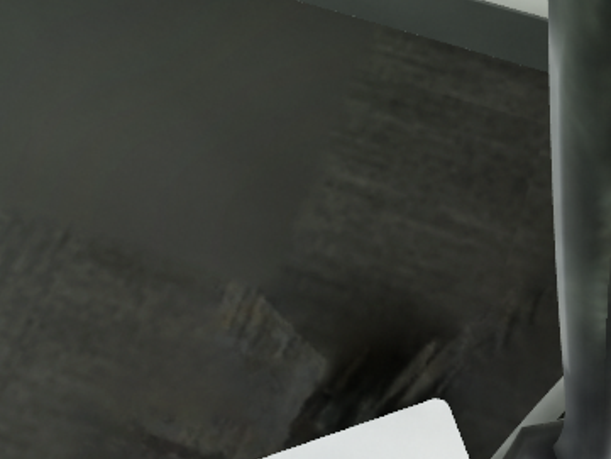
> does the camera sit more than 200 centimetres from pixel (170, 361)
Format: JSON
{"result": false}
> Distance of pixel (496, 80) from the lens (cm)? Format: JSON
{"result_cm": 110.8}
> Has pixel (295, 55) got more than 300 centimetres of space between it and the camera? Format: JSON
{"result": false}
